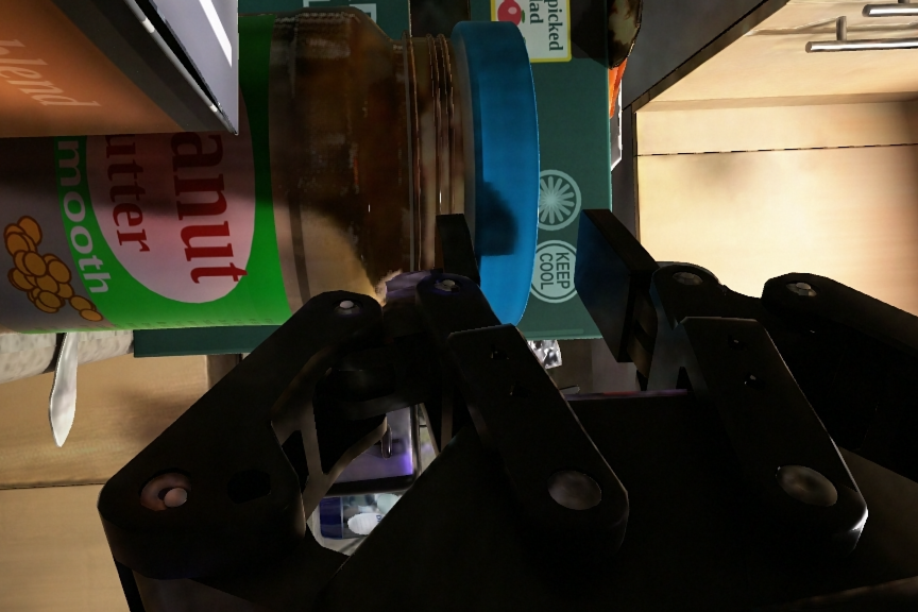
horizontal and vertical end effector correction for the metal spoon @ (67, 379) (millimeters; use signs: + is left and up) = (+186, -117)
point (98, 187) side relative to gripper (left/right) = left
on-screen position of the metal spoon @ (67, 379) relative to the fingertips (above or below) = below
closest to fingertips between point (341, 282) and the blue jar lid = blue jar lid
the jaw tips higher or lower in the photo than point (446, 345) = higher
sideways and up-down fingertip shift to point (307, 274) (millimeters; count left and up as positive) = (+56, -16)
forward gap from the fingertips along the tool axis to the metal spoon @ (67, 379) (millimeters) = 114
